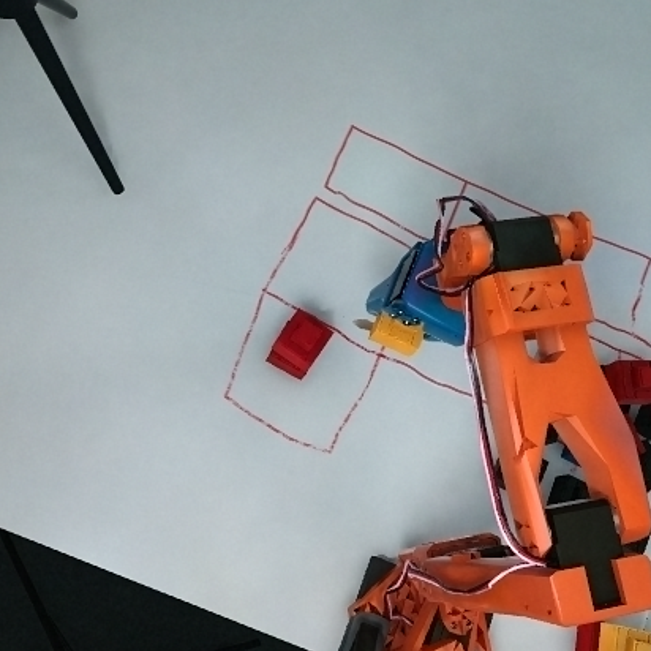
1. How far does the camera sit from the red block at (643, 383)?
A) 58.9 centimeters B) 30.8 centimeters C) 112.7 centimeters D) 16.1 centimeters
A
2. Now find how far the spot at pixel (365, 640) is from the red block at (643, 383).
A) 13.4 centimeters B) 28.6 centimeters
B
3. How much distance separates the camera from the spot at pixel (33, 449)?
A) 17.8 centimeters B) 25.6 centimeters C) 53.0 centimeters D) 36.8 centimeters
C
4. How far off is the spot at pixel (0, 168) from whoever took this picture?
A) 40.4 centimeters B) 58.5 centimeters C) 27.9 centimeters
B
